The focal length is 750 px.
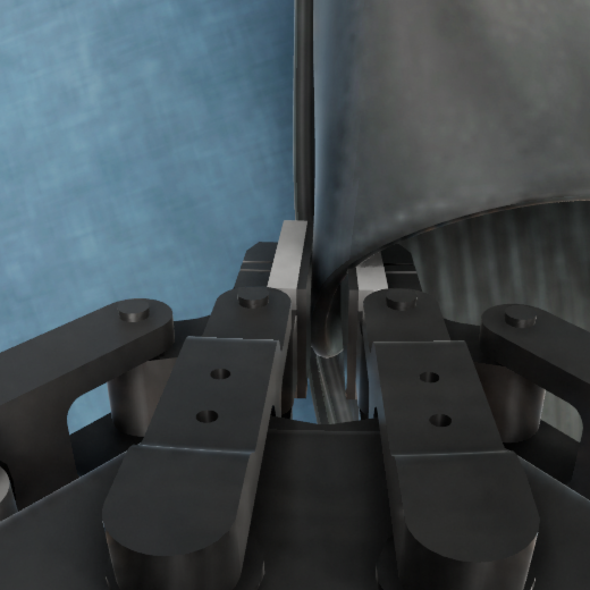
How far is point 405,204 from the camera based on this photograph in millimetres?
125

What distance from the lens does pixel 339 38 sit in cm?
13.4

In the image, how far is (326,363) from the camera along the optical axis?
0.163 m

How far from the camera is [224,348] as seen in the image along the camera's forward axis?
95 millimetres

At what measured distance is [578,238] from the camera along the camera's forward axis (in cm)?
17.9

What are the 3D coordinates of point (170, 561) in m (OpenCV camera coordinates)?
(-0.010, 0.022, 0.059)

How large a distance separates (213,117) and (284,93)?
0.068ft

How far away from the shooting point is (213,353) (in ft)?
0.308

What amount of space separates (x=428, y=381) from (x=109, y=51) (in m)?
0.153

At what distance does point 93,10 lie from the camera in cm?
19.9

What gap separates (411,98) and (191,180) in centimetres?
9.4

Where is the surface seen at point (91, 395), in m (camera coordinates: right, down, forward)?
(-0.059, 0.030, 0.209)

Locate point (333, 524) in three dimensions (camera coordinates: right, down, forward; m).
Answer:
(0.004, 0.024, 0.074)

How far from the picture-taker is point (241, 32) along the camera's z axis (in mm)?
200

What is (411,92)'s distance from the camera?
4.89 inches
